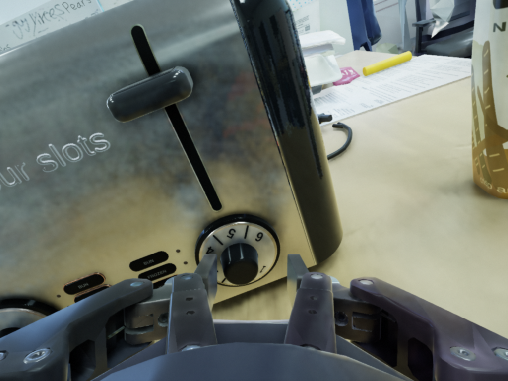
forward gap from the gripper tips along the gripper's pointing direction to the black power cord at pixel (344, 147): 18.2 centimeters
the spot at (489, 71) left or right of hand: right
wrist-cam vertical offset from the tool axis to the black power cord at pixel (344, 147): up: 8.4 centimeters
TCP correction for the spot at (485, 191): right: 17.4 centimeters; up: 4.1 centimeters
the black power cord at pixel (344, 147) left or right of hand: right
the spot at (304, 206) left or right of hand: right
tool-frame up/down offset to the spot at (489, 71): up: 11.7 centimeters
